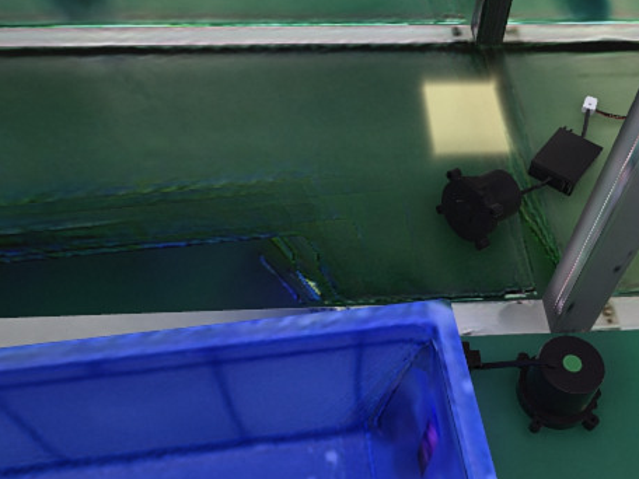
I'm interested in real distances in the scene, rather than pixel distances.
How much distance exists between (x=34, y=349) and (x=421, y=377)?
0.266 m

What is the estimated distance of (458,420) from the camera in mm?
402

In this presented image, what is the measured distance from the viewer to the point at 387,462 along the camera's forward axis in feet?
1.793

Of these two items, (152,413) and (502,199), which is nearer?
(152,413)

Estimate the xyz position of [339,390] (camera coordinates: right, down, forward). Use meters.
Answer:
(0.016, 0.118, 0.516)

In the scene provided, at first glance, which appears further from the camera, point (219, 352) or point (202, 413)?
point (202, 413)

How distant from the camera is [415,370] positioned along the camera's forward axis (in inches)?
19.33

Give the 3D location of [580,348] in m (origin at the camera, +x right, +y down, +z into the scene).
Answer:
(0.220, 0.092, 0.543)

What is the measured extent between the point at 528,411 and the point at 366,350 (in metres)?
0.189

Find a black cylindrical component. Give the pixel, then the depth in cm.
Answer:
(561, 395), 52.6 cm

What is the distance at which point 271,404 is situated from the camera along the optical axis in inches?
20.51

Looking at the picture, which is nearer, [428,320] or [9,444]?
[428,320]

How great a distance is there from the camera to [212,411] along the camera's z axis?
519mm

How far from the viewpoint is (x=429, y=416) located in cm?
48.4

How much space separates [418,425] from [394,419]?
0.132 ft

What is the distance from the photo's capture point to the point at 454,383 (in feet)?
1.369

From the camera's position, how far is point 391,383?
1.695ft

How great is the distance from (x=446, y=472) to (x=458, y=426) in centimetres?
6.1
